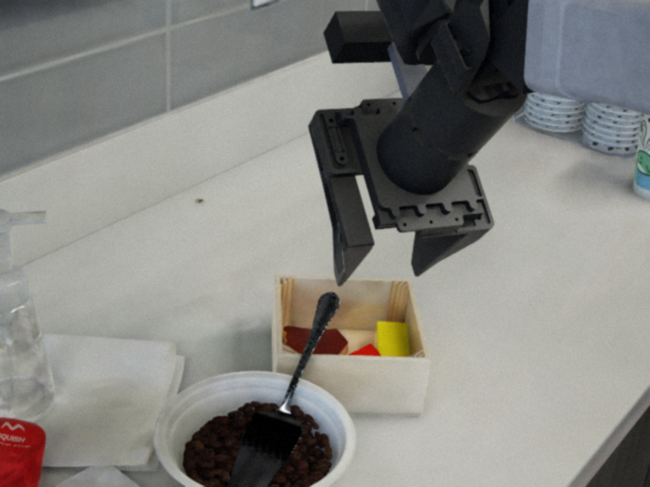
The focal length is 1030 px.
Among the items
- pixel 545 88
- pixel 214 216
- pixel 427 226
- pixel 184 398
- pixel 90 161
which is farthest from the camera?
pixel 214 216

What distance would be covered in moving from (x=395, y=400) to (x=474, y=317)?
0.193 m

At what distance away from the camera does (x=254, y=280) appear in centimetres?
109.5

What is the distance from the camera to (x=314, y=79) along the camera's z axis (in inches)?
55.56

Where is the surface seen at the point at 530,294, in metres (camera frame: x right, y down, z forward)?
(0.221, 0.055, 1.107)

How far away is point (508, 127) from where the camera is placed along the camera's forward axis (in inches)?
59.47

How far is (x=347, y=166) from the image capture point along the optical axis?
701 mm

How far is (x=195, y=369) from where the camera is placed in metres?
0.953

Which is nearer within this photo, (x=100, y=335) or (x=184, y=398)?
(x=184, y=398)

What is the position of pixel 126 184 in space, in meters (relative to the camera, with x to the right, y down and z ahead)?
(-0.227, -0.067, 1.177)

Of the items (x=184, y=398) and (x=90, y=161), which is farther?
(x=90, y=161)

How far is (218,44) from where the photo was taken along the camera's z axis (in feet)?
4.060

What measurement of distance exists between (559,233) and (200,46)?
1.579 ft

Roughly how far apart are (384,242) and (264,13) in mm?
337

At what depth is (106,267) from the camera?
109.7cm

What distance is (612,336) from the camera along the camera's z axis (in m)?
1.046

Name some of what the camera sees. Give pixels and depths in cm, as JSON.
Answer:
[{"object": "metal utensil", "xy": [256, 455], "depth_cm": 81.2}]

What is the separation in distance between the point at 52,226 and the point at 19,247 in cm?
4.4
